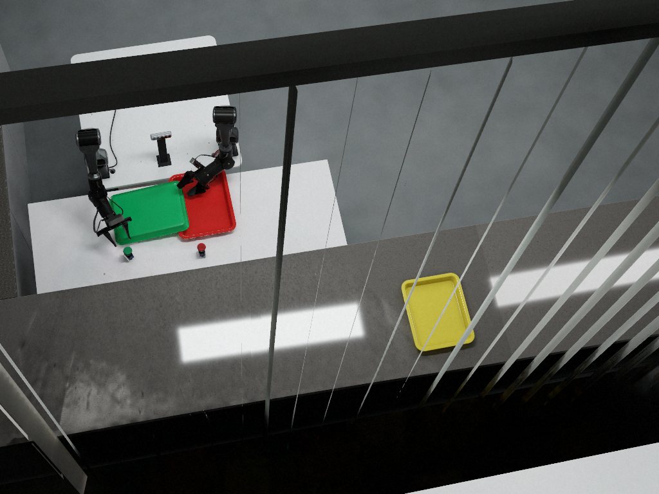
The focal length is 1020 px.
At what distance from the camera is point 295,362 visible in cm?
414.6

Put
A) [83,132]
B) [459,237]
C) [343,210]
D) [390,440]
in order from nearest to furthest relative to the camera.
[83,132], [459,237], [390,440], [343,210]

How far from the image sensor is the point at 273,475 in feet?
15.721

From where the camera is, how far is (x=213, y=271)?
4273 mm

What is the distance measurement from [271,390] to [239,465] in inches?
33.84

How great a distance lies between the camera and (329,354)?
417.2 cm

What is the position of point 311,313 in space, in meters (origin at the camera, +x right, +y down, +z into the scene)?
(-0.074, 0.278, 4.235)

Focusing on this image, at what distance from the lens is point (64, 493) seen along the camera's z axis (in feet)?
15.366

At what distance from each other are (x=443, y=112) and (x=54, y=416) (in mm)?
2783

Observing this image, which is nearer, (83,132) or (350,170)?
(83,132)

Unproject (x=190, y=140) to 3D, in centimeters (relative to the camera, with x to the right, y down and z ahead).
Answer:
(-63.1, -48.5, 462.5)

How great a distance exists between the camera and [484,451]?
491.7 centimetres

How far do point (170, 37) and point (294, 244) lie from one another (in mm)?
1868

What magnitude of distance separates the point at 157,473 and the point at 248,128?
1.900 metres

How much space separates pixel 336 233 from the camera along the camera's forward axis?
4.494 m

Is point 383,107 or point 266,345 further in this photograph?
point 383,107

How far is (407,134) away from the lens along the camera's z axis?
5.587 meters

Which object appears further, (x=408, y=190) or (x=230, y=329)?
(x=408, y=190)

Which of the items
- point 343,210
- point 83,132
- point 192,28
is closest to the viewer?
point 83,132

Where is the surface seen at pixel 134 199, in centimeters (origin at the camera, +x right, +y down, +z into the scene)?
(-85.3, -20.7, 443.9)

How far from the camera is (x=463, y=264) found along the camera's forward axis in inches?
172.42

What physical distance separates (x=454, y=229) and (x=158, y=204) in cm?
129.6

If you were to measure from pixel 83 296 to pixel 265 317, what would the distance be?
0.754m
